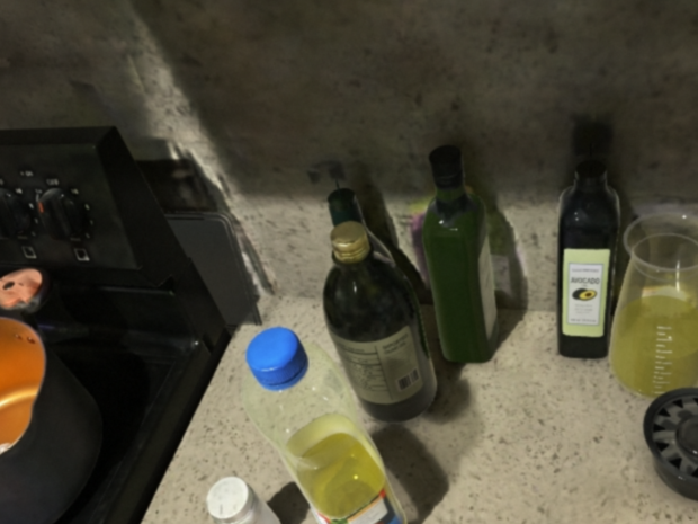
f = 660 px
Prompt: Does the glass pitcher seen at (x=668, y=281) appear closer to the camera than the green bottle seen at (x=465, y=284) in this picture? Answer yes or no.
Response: yes

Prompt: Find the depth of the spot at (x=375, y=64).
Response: ~61.8 centimeters

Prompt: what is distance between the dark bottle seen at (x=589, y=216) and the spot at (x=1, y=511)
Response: ~60.4 centimeters

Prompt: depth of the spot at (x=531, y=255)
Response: ~73.5 centimeters

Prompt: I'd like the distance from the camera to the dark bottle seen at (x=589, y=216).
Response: ~59.7 centimeters

